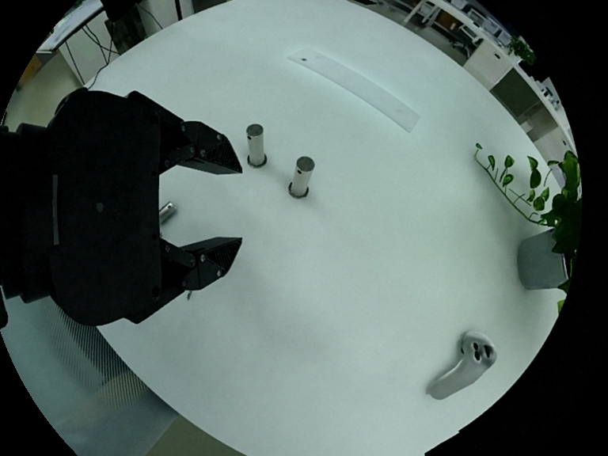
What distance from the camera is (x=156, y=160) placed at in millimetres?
70

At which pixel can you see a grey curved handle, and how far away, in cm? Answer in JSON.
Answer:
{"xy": [478, 357], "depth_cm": 21.0}

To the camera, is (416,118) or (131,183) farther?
(416,118)

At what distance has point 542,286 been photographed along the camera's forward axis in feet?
0.83

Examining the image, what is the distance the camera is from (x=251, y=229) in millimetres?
262

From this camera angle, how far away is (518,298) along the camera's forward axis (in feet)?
0.98

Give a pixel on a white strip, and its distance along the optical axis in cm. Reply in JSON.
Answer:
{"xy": [396, 111], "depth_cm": 35.4}

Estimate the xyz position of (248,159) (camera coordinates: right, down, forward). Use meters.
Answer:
(-0.074, -0.092, 0.282)

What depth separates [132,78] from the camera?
0.31 m

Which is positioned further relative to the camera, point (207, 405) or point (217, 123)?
point (217, 123)

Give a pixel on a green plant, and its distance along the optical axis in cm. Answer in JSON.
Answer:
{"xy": [538, 265], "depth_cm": 25.7}

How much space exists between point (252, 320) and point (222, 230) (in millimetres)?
112

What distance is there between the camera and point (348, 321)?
0.817 feet

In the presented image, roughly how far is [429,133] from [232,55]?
434 mm

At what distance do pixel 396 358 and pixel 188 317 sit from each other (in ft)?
0.88

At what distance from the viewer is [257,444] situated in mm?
186

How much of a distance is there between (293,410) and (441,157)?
471mm

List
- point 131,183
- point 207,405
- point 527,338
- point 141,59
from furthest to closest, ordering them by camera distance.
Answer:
1. point 141,59
2. point 527,338
3. point 207,405
4. point 131,183

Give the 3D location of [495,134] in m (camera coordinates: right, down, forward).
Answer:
(0.555, -0.271, 0.427)

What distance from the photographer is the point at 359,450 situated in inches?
7.71
